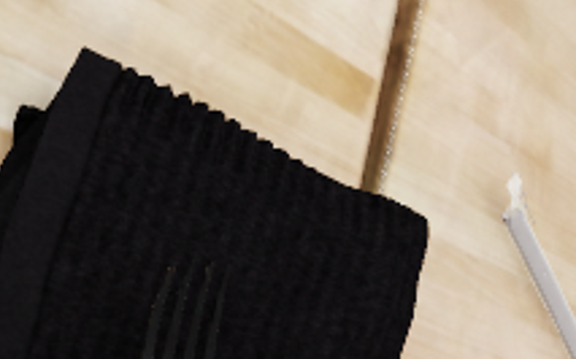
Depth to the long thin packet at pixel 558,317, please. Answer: 368 millimeters
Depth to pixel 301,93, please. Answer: 283 millimeters
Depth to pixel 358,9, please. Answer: 317 millimeters
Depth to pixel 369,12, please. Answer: 322 millimeters
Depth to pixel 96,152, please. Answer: 179 millimeters
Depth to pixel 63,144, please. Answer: 175 millimeters
